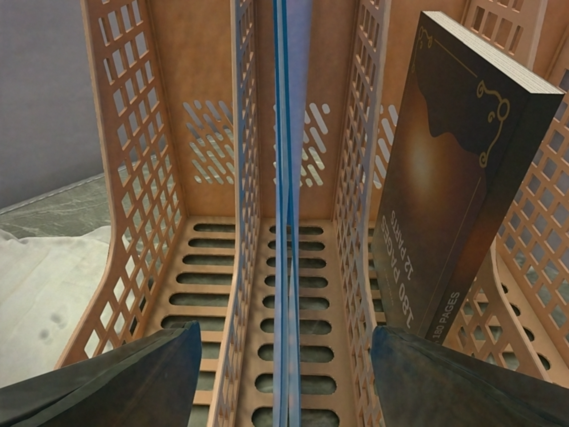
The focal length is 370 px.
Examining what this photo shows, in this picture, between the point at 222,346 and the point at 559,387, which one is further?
the point at 222,346

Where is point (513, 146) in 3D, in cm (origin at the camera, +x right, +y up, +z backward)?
(8.5, 2.5, -13.8)

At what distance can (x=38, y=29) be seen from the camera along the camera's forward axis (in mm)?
406

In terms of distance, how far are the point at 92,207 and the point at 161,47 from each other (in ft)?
0.73

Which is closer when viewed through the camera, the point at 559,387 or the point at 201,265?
the point at 559,387

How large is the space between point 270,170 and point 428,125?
0.18 metres

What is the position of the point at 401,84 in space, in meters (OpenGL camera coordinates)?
(0.098, 0.108, -0.311)

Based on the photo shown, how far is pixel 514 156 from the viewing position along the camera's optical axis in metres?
0.14

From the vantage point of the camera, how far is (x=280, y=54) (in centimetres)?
20.2

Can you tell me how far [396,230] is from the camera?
0.917 feet

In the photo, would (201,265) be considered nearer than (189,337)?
No

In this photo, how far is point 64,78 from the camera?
44.5cm

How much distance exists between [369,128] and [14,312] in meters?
0.30

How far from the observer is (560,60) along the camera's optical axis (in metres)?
0.29

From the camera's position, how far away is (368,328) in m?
0.21

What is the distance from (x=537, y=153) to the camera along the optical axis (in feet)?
1.11

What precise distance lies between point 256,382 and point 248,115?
19.4 cm
